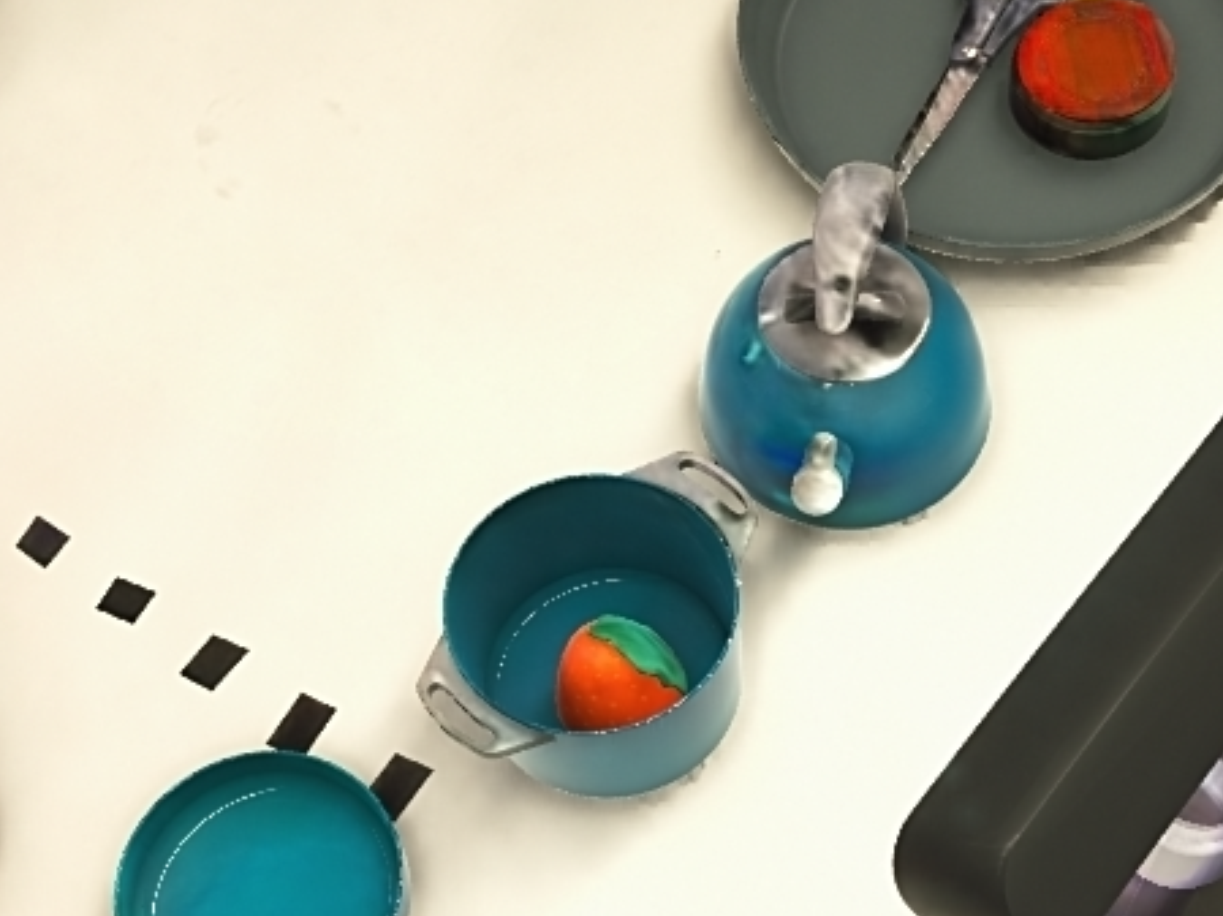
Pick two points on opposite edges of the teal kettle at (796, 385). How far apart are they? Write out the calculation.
Physical size ≈ 12.1 cm
Edge pixels: (704, 436), (959, 296)
Size in pixels = sqrt((959 - 704)^2 + (436 - 296)^2) = 291 px
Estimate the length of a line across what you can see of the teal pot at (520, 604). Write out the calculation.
Physical size ≈ 13.0 cm
Edge pixels: (551, 785), (642, 464)
Size in pixels = sqrt((642 - 551)^2 + (785 - 464)^2) = 334 px
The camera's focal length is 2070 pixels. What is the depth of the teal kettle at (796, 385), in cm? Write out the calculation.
Depth = focal length * physical size / size in pixels = 2070 * 12.1 / 291 = 86.1 cm
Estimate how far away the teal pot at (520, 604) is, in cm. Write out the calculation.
Depth = focal length * physical size / size in pixels = 2070 * 13.0 / 334 = 80.6 cm
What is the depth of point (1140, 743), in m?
0.387
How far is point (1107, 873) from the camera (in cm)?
38.7
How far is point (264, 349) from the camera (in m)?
0.928
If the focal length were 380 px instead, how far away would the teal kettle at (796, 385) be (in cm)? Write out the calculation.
Depth = focal length * physical size / size in pixels = 380 * 12.1 / 291 = 15.8 cm
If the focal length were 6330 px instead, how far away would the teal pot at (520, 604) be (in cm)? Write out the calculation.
Depth = focal length * physical size / size in pixels = 6330 * 13.0 / 334 = 246.4 cm
